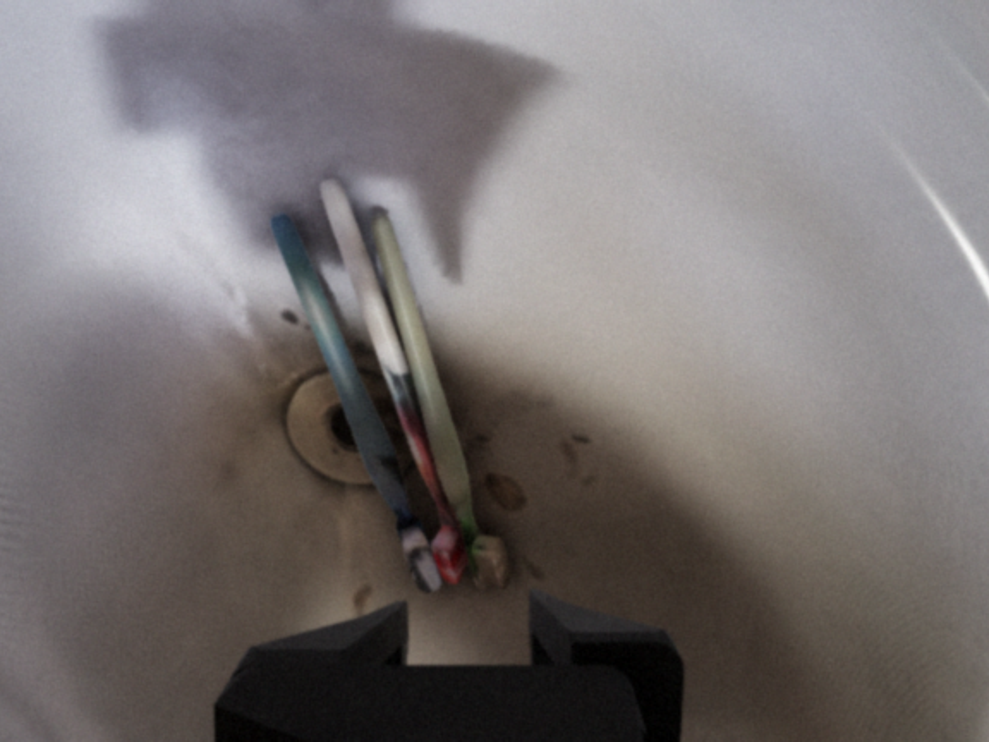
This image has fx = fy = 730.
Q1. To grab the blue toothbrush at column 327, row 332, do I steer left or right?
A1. left

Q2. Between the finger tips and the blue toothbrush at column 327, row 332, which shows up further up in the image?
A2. the blue toothbrush at column 327, row 332

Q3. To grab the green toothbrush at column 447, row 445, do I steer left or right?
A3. left

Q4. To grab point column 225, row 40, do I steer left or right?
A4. left

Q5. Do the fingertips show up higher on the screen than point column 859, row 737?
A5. yes

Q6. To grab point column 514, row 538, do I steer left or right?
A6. right

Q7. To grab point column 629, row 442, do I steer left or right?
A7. right

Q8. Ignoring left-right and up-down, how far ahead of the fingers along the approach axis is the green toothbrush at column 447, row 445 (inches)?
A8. about 4 inches

